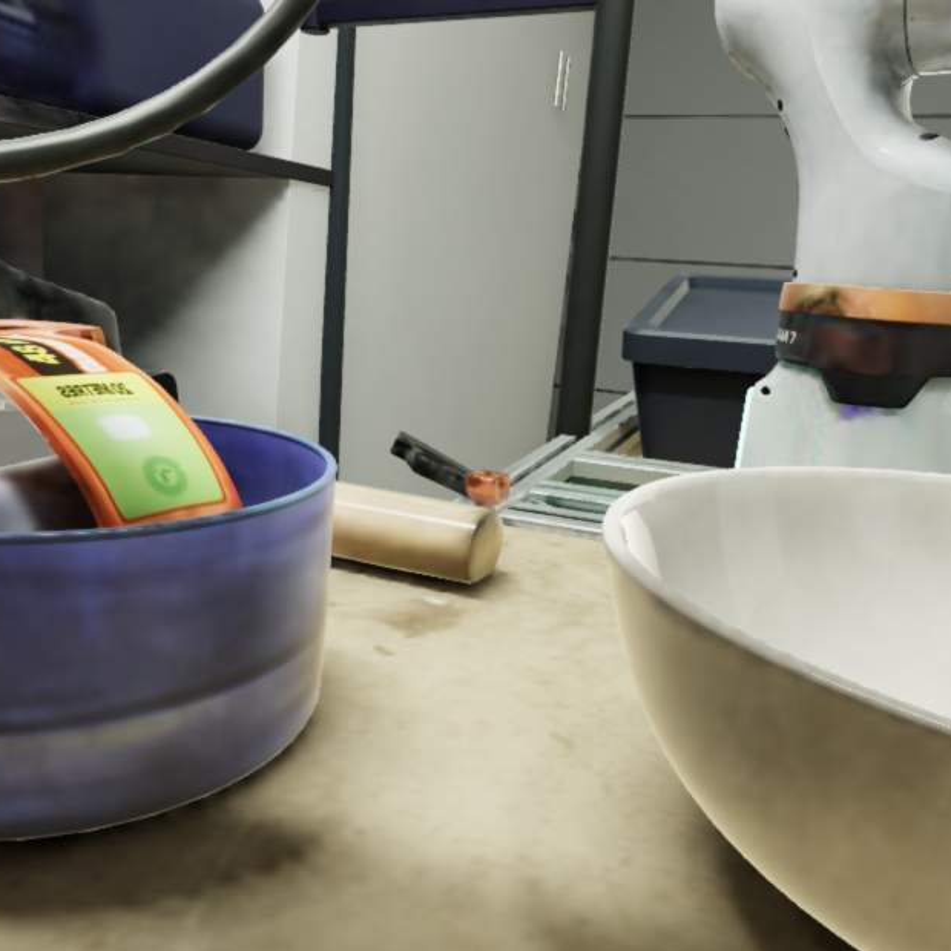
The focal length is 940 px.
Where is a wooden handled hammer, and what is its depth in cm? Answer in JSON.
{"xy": [414, 526], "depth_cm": 26.2}
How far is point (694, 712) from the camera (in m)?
0.111
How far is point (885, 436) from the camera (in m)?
0.567
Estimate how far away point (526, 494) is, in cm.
71.1
